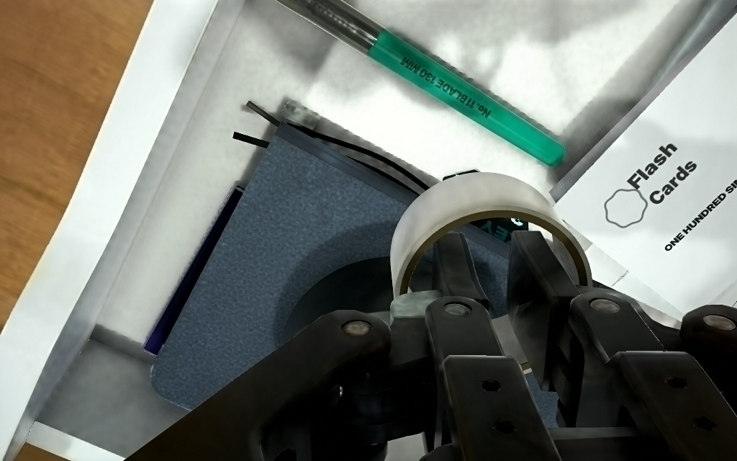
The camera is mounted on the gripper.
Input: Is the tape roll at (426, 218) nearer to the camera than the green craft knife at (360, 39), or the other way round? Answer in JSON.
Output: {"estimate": "tape roll"}
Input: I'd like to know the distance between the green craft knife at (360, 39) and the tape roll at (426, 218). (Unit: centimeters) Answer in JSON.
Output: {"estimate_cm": 12.3}
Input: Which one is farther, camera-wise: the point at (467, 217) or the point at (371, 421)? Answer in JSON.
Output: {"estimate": "point at (467, 217)"}
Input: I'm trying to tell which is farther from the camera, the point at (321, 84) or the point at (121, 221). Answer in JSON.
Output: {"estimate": "point at (321, 84)"}
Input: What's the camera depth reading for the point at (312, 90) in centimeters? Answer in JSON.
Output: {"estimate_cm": 27.9}
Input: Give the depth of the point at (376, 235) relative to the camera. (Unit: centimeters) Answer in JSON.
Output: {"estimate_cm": 27.6}
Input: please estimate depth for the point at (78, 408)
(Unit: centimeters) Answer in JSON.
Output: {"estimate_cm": 28.9}
